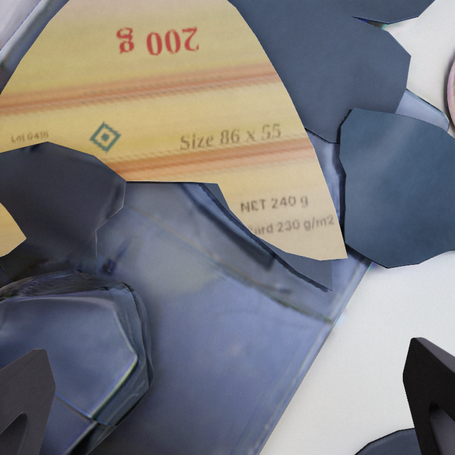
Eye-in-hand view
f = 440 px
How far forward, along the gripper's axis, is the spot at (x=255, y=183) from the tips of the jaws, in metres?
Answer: 0.162 metres
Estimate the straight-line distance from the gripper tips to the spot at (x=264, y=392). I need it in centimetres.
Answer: 15.8 centimetres
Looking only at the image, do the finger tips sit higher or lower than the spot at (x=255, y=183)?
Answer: Lower
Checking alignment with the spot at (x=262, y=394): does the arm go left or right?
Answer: Right
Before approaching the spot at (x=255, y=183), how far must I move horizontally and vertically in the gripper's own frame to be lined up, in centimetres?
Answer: Right: 1.5 centimetres, down: 1.9 centimetres
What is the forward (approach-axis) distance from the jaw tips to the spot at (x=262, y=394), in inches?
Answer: 3.8 inches
